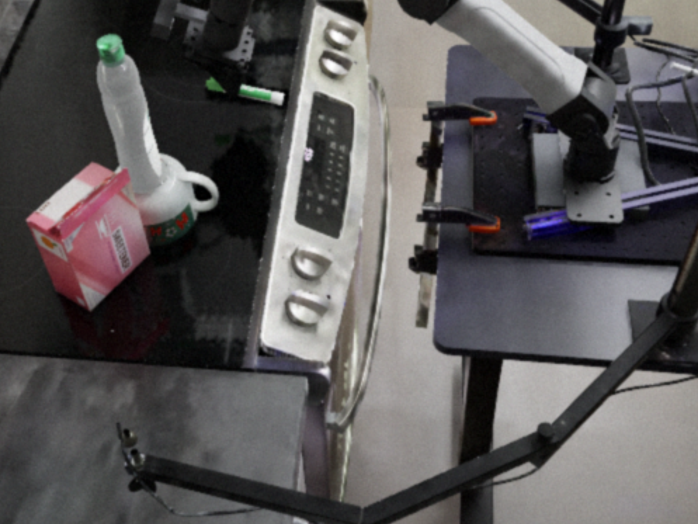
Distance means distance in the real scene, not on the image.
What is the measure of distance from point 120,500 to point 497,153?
0.717 meters

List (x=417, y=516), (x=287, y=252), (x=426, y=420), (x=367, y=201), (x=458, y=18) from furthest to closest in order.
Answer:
1. (x=367, y=201)
2. (x=426, y=420)
3. (x=417, y=516)
4. (x=287, y=252)
5. (x=458, y=18)

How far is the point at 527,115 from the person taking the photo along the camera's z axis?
139.8 centimetres

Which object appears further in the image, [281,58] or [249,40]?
[281,58]

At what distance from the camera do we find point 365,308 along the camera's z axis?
2.376 meters

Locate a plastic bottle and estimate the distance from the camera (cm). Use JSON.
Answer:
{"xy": [134, 114], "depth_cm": 114.2}

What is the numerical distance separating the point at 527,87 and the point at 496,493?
1109 millimetres

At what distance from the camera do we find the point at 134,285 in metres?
1.257

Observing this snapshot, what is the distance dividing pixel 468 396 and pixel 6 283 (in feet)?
2.838

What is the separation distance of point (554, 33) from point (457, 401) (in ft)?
4.587

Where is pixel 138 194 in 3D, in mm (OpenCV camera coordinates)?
(-286, -92, 1249)

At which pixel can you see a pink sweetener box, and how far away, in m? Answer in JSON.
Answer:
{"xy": [100, 236], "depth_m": 1.175}

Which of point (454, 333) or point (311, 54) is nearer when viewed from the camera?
point (454, 333)

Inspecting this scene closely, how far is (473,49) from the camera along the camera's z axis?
155.6 cm

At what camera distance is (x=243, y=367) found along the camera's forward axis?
46.25 inches

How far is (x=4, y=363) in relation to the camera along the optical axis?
1.186m

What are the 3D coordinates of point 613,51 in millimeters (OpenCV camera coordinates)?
(400, -323, 1484)

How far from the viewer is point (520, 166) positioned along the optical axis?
136.7cm

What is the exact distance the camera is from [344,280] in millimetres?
1320
